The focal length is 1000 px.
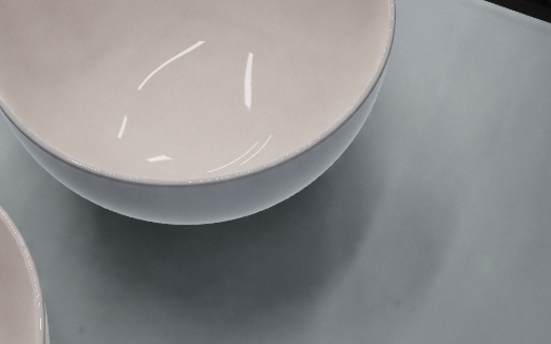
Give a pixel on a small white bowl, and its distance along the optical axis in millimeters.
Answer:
(145, 112), 329 millimeters

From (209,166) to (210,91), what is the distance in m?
0.03

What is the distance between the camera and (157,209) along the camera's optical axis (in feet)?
0.87

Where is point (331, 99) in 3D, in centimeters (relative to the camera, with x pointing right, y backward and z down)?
(1.8, -31.5, -2.3)

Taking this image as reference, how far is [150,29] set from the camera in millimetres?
340

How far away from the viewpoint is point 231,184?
0.26 m

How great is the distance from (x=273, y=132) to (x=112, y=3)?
0.232 feet

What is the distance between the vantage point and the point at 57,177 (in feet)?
0.90

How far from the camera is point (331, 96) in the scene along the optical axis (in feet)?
1.04

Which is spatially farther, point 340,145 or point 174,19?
point 174,19

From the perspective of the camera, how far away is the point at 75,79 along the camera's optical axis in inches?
12.75

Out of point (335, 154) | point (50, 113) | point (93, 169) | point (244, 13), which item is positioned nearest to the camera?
point (93, 169)

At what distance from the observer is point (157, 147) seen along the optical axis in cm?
32.2

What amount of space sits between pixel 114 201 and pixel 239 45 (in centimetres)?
9.5

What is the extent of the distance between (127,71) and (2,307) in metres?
0.10

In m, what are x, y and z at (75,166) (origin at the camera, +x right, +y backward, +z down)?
(-0.052, -0.256, -0.001)

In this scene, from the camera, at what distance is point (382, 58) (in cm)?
27.3

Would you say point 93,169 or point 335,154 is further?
point 335,154
